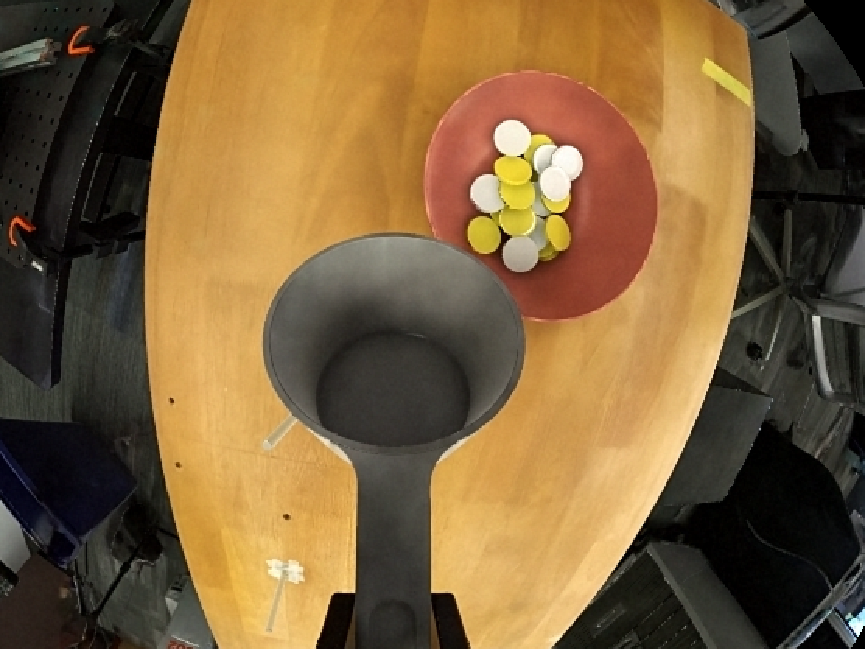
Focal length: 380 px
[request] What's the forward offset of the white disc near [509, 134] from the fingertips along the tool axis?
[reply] About 13.3 centimetres.
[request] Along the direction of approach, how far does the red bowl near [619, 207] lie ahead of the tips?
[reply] 13.8 centimetres from the fingertips.
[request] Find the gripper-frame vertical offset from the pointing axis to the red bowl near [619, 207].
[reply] The gripper should go 20.0 centimetres up.
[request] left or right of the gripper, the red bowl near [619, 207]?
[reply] Right, no doubt.
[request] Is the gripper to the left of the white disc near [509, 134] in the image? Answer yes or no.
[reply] Yes
